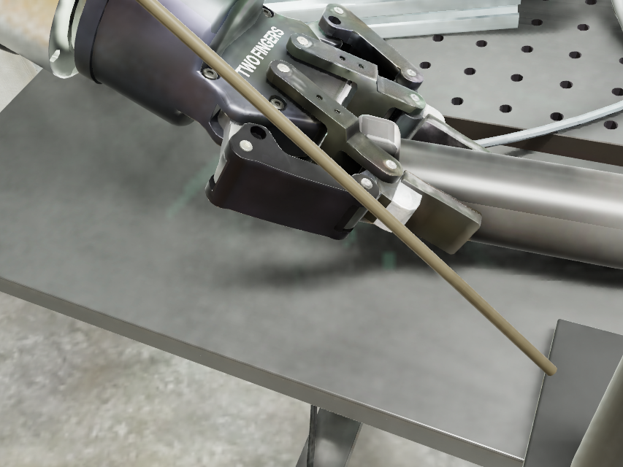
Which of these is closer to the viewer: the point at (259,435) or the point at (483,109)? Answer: point at (483,109)
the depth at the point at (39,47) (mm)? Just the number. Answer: 256
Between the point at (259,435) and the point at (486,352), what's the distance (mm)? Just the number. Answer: 886
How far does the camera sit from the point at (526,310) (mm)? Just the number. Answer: 289
